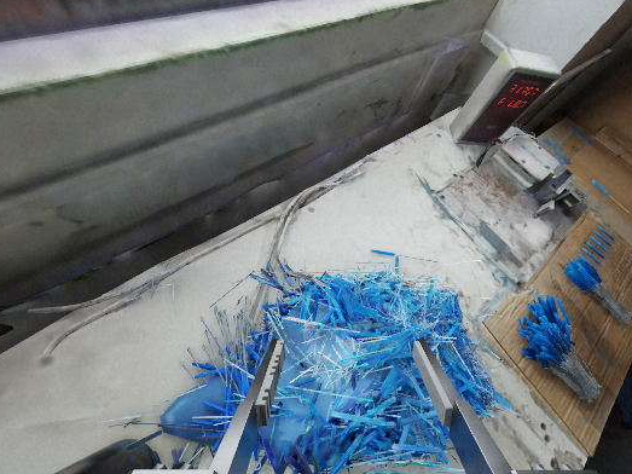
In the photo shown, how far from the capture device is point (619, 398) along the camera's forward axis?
77.8 cm

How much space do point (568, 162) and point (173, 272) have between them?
92.5cm

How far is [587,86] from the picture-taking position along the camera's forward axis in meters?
0.661

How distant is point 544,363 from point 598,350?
150 mm

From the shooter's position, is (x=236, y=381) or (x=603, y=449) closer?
(x=236, y=381)

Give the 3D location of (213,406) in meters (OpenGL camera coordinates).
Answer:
(-0.111, -0.189, -0.277)

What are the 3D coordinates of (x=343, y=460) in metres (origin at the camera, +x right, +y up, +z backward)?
(0.025, -0.186, -0.198)

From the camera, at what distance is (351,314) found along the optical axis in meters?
0.247

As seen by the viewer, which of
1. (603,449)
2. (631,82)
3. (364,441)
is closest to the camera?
(364,441)

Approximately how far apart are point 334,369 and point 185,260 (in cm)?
27.0

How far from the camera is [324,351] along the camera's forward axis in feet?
0.826

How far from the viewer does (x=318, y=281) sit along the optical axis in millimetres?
251

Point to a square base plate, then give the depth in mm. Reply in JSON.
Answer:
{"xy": [502, 220], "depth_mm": 481}

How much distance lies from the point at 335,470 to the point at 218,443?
0.138m

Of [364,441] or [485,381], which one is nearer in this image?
[364,441]

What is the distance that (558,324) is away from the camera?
0.342 metres

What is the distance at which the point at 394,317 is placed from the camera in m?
0.264

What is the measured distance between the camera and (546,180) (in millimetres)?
548
